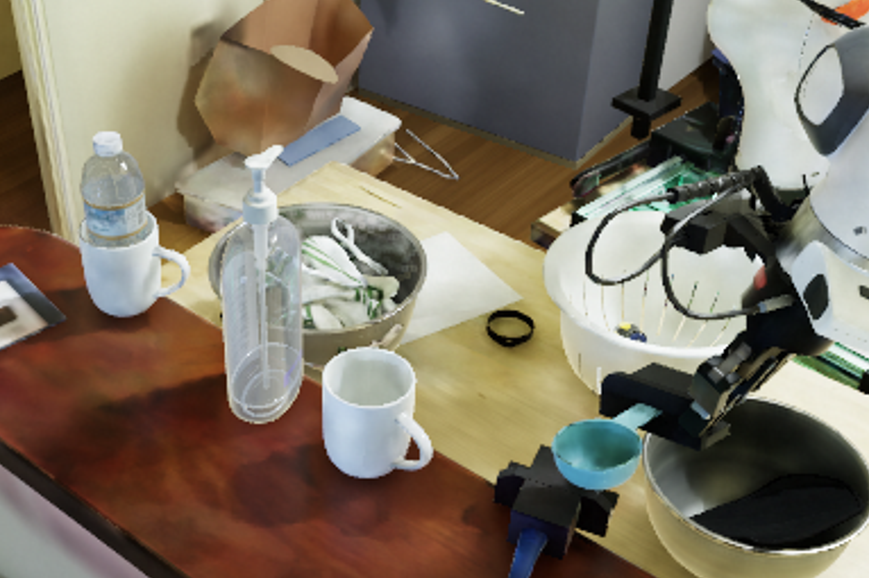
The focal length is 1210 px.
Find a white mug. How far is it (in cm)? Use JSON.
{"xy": [377, 415], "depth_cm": 104.8}
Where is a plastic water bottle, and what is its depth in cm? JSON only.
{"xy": [105, 211], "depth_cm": 122.3}
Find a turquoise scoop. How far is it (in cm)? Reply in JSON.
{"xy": [636, 397], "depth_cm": 104.5}
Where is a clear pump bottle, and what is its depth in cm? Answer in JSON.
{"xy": [275, 284], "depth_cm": 107.4}
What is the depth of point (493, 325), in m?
1.531
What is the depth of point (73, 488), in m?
1.118
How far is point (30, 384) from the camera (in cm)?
123.3
